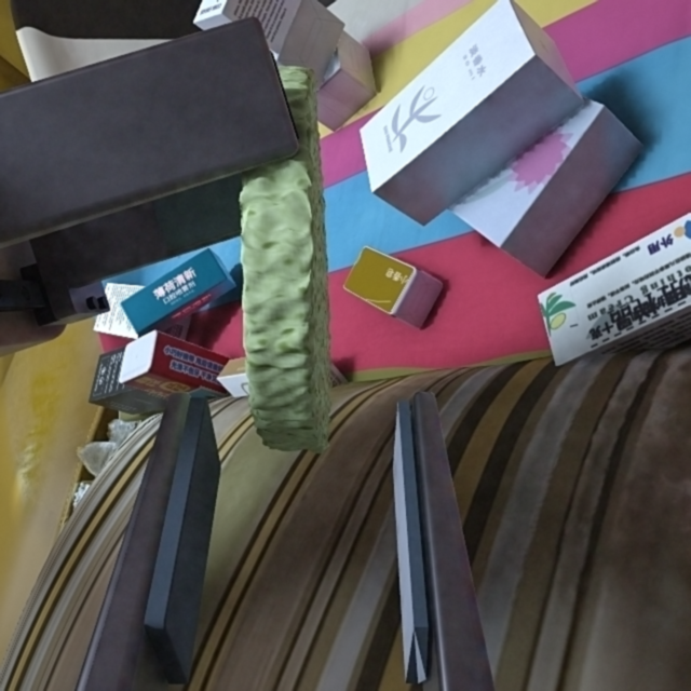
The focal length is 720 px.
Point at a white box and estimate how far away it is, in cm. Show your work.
Location: (419, 131)
Edges: (381, 199), (553, 40)
Apparent span = sqrt((553 - 381)^2 + (199 - 40)^2) = 234 px
True span ≈ 9.2 cm
Depth = focal length * true span / apparent span = 720 * 9.2 / 234 = 28.3 cm
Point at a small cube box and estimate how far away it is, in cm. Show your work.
Location: (356, 87)
Edges: (330, 130), (365, 48)
Apparent span = sqrt((365 - 330)^2 + (130 - 48)^2) = 89 px
True span ≈ 5.7 cm
Depth = focal length * true span / apparent span = 720 * 5.7 / 89 = 46.1 cm
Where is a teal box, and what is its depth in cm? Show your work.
Location: (209, 285)
Edges: (130, 323), (224, 265)
Apparent span = sqrt((224 - 130)^2 + (323 - 265)^2) = 110 px
True span ≈ 7.2 cm
Depth = focal length * true span / apparent span = 720 * 7.2 / 110 = 47.1 cm
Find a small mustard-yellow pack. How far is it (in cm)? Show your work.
Location: (412, 308)
Edges: (381, 310), (405, 262)
Apparent span = sqrt((405 - 381)^2 + (310 - 262)^2) = 54 px
True span ≈ 2.6 cm
Depth = focal length * true span / apparent span = 720 * 2.6 / 54 = 34.7 cm
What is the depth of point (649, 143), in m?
0.290
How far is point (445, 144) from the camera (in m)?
0.285
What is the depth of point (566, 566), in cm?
19.7
